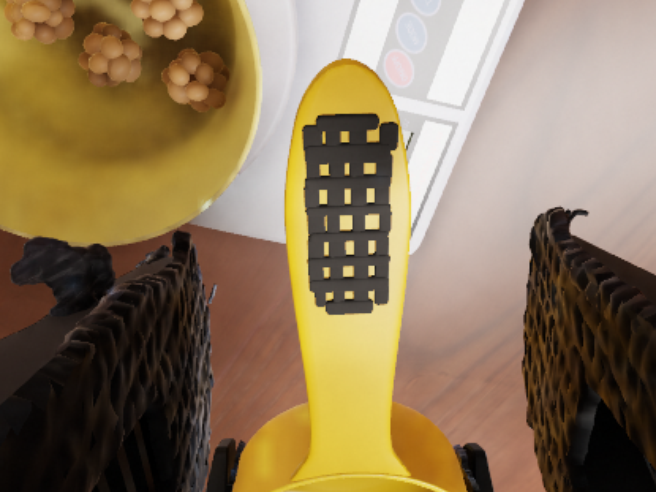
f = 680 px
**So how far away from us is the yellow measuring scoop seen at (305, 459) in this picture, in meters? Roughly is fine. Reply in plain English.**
The yellow measuring scoop seen at (305, 459) is at a depth of 0.15m.

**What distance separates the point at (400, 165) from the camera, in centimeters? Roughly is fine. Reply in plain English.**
The point at (400, 165) lies at roughly 11cm from the camera.

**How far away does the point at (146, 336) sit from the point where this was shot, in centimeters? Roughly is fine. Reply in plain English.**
Relative to the camera, the point at (146, 336) sits at a depth of 6cm.

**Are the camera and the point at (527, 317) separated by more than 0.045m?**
Yes

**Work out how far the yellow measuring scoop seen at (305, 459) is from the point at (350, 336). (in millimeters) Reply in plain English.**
The estimated distance from the point at (350, 336) to the yellow measuring scoop seen at (305, 459) is 38mm.

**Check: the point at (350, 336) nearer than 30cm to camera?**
Yes

